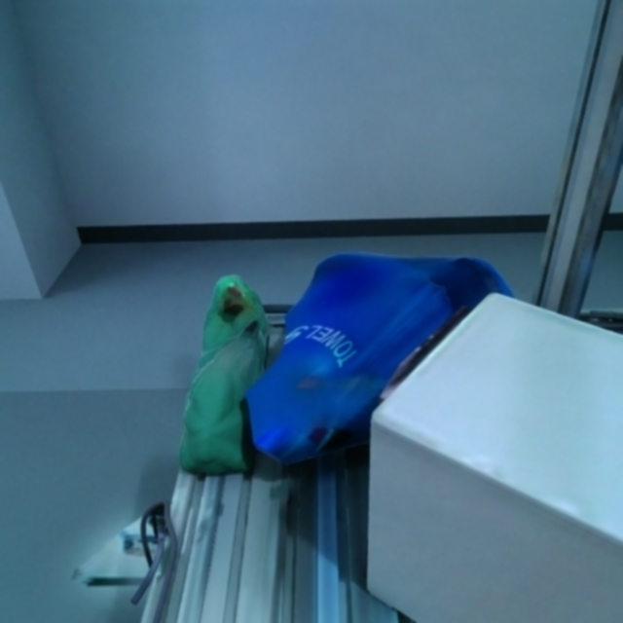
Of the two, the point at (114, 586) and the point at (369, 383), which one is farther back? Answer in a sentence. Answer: When the point at (114, 586) and the point at (369, 383) are compared by camera distance, the farther is the point at (114, 586).
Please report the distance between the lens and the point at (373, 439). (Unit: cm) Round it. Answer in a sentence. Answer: By my estimate, the point at (373, 439) is 35 centimeters from the camera.
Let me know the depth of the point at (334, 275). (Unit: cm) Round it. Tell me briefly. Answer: The point at (334, 275) is at a depth of 60 centimeters.
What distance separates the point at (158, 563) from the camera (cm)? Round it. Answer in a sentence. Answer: From the viewpoint of this photo, the point at (158, 563) is 48 centimeters away.
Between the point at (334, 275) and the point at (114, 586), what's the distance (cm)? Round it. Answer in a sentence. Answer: As the crow flies, the point at (334, 275) to the point at (114, 586) is 101 centimeters.
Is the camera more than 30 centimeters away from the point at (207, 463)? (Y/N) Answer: Y
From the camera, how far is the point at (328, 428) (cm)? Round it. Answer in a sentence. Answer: The picture puts the point at (328, 428) at a depth of 51 centimeters.
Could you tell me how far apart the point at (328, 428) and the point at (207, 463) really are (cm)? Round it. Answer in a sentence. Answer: The segment joining the point at (328, 428) and the point at (207, 463) has a length of 12 centimeters.
